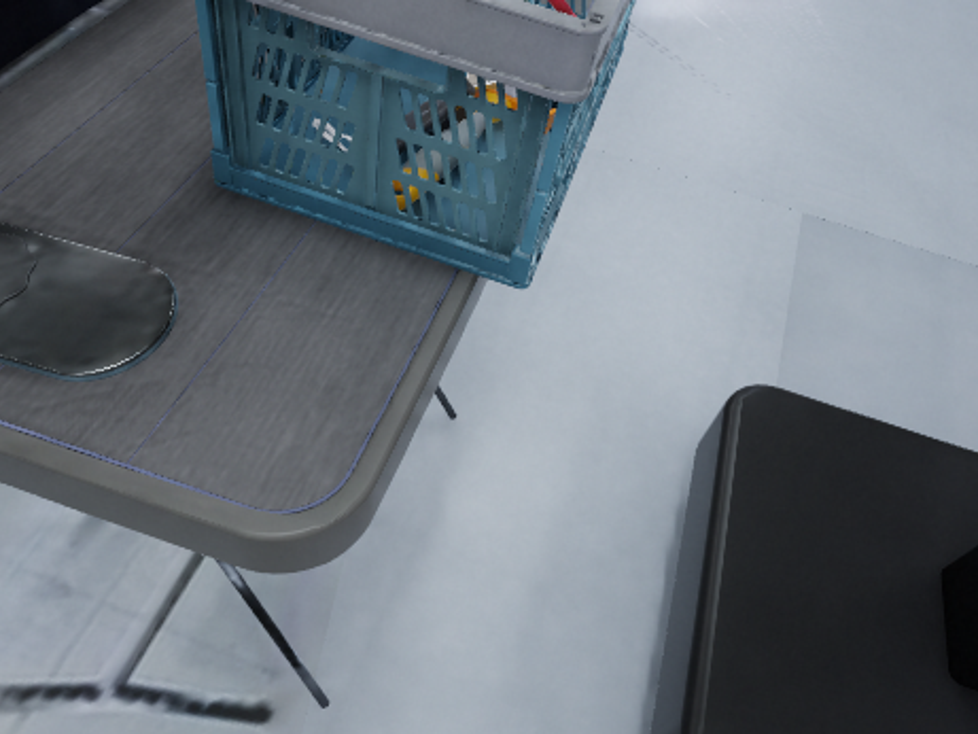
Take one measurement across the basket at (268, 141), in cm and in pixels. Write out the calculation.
Physical size ≈ 20.4 cm
Opposite edges: (214, 144), (585, 144)
Apparent size = 585 − 214 = 371 px
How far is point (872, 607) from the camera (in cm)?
90.1
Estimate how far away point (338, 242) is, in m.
0.435
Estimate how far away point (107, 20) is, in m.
0.547
